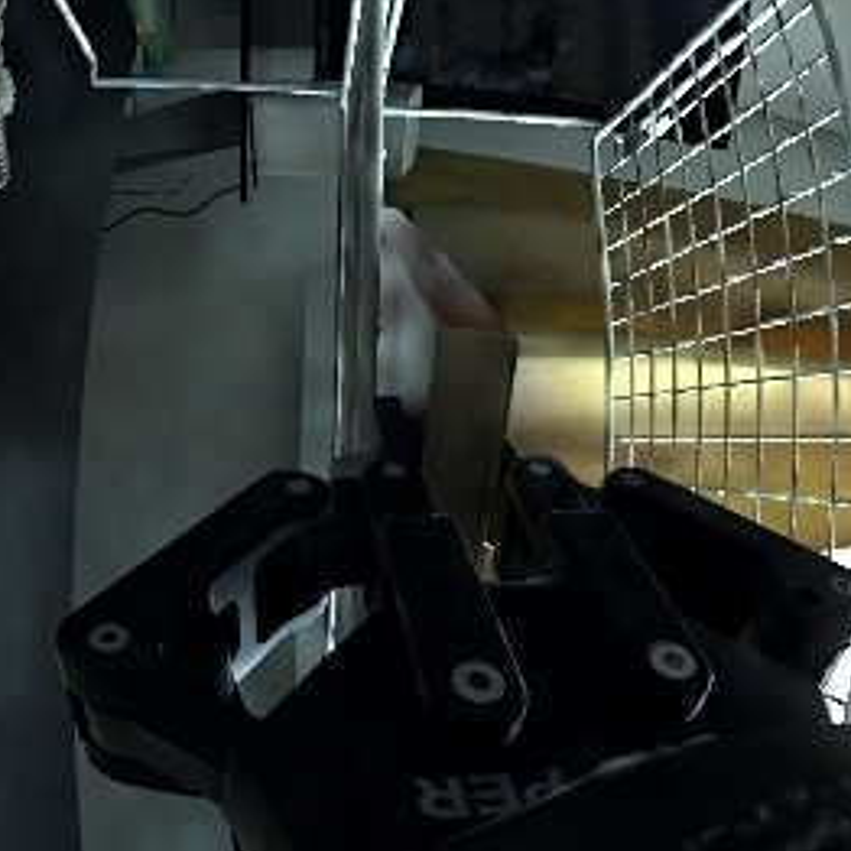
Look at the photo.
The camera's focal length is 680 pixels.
The sideways correction needed to align the end effector with the spot at column 4, row 547 is 0.20 metres left.
For alignment with the white wire shelf rack at pixel column 365, row 362, the direction of travel is left.
Measured in the wrist cam image, the spot at column 4, row 547's vertical distance from the end effector's aim line is 0.13 metres down.
